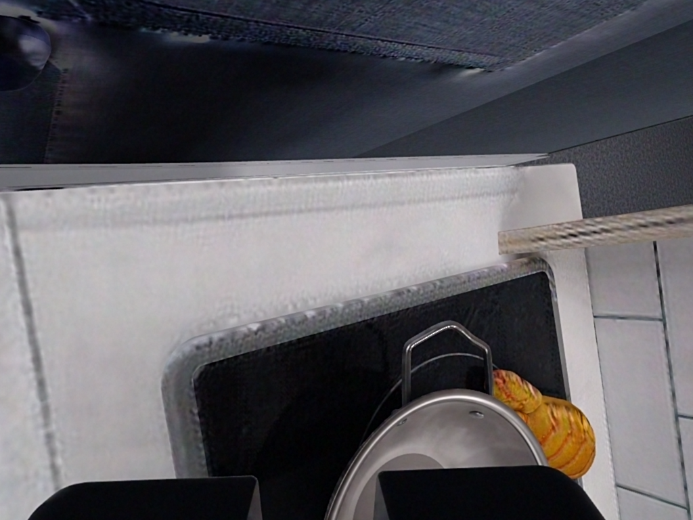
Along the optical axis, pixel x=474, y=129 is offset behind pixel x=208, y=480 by 518 millimeters.
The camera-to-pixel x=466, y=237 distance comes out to 215 millimeters.
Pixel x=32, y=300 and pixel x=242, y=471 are 77 millimeters apart.
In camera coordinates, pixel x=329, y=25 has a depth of 235 millimeters.
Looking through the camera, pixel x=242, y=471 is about 146 millimeters away.
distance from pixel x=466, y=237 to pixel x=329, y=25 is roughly 125 millimeters
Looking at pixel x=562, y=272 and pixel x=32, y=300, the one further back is pixel x=562, y=272.
